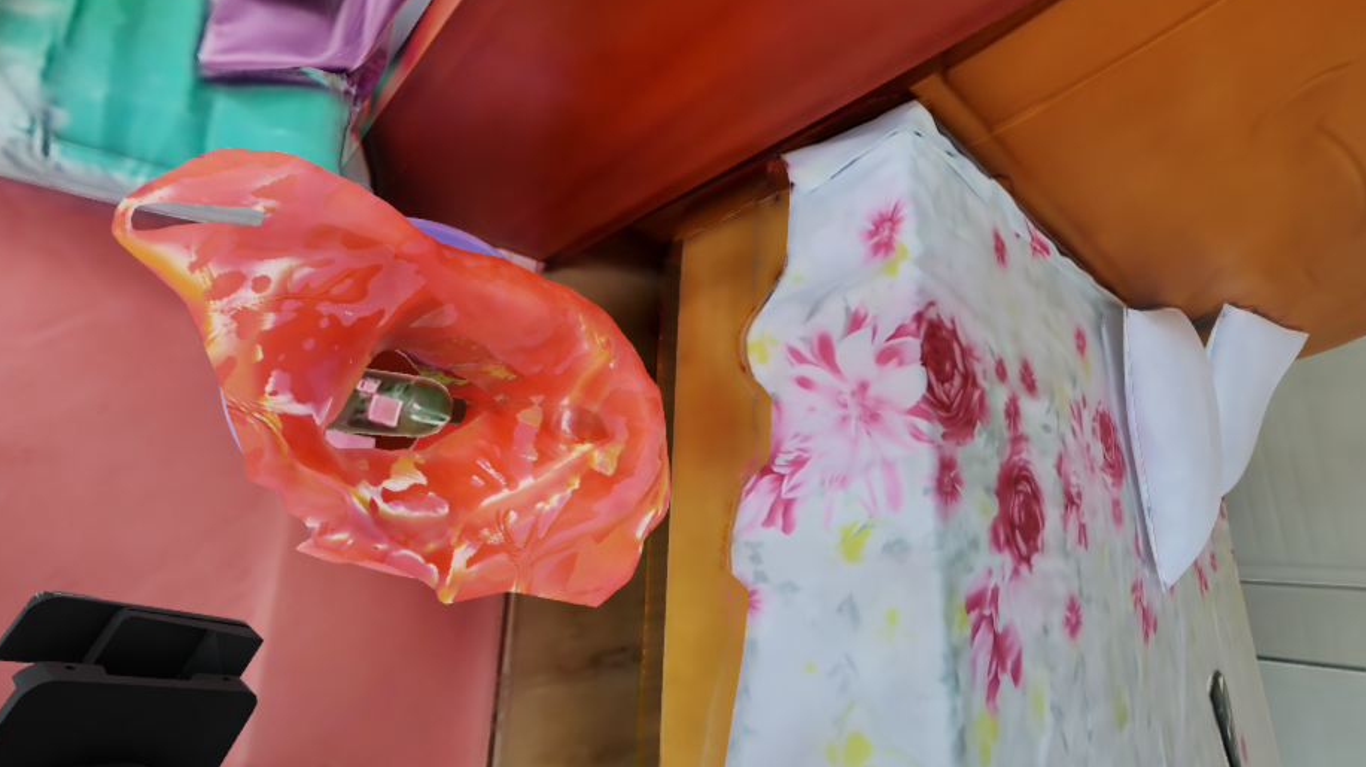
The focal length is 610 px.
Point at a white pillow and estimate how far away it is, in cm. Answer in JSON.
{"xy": [1155, 384], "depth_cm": 99.1}
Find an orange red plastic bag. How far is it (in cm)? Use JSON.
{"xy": [481, 325], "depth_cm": 52.6}
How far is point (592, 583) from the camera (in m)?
0.522
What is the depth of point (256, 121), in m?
0.583
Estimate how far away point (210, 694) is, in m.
0.209
